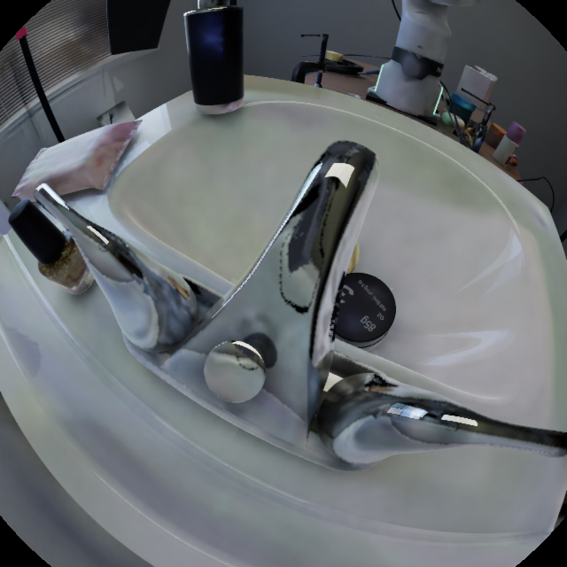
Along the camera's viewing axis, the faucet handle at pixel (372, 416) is 59 millimeters out.
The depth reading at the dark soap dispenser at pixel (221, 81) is 209 millimeters.
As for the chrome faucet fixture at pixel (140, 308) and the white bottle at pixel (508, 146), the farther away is the white bottle.
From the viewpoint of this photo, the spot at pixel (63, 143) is 188 millimeters away.
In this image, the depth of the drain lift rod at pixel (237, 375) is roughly 68 millimeters.
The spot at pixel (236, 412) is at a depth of 88 millimeters.
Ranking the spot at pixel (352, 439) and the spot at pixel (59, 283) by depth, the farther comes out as the spot at pixel (59, 283).
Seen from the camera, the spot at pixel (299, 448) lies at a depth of 85 millimeters.
